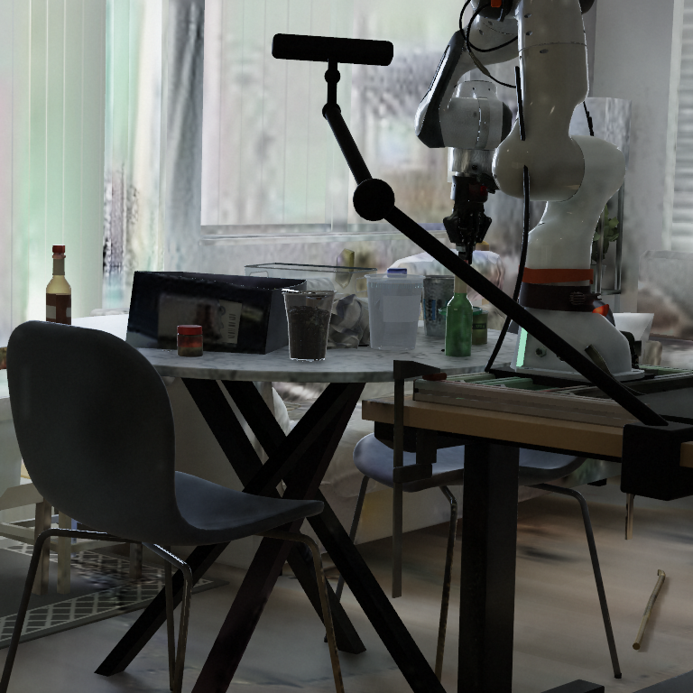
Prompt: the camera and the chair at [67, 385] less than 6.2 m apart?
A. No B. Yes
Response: B

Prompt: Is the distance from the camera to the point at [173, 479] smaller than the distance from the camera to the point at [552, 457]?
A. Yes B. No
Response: A

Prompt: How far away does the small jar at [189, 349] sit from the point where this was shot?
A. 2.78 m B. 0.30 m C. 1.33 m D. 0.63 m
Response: A

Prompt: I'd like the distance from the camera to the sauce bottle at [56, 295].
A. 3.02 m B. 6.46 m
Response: A

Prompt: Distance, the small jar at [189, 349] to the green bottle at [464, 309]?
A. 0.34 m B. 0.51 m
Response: B

